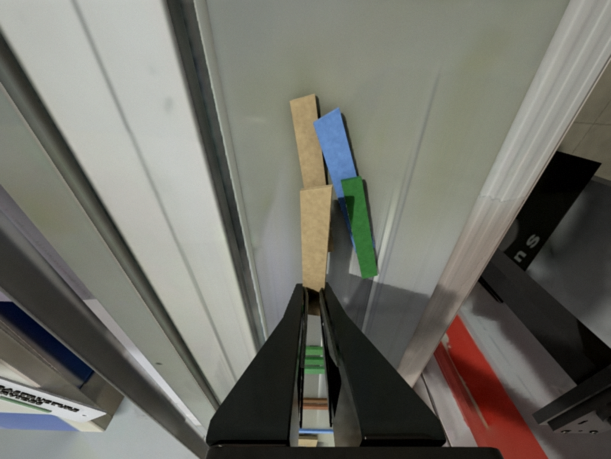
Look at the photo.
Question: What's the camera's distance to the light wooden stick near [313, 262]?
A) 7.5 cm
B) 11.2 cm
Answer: B)

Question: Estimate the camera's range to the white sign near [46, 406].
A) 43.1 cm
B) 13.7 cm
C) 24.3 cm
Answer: A)

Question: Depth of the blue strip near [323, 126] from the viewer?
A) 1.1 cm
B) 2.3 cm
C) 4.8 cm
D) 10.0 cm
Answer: D)

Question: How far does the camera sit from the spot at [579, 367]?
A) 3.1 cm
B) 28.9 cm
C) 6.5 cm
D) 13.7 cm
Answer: B)

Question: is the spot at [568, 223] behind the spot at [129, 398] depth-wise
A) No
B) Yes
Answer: B)

